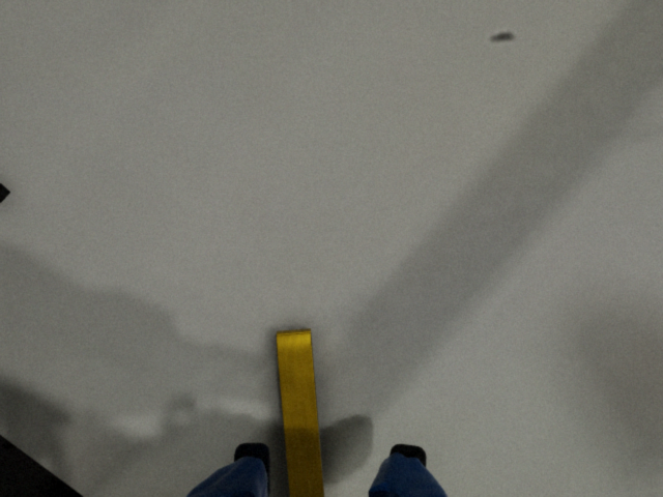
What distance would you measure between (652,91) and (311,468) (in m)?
0.190

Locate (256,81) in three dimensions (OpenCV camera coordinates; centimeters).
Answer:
(-2.7, -6.1, 19.6)

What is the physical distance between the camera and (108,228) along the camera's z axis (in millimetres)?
201

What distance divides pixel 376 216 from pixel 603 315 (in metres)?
0.097

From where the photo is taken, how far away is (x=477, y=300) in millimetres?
207

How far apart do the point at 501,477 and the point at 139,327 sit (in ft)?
0.506

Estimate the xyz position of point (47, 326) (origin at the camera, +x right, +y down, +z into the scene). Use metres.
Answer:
(-0.108, 0.030, 0.204)

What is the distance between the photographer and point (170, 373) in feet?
0.680

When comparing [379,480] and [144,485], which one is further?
[144,485]

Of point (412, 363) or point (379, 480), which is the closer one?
point (379, 480)

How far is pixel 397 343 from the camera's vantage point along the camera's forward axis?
208 millimetres

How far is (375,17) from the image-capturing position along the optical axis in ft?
0.640

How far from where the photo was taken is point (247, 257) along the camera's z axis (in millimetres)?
203

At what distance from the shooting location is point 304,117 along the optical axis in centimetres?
19.8

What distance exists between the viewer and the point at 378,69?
0.197 metres

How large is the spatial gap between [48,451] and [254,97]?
0.517 ft

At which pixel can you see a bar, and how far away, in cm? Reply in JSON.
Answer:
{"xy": [297, 356], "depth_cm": 19.9}

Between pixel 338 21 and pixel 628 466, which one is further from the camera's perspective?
pixel 628 466
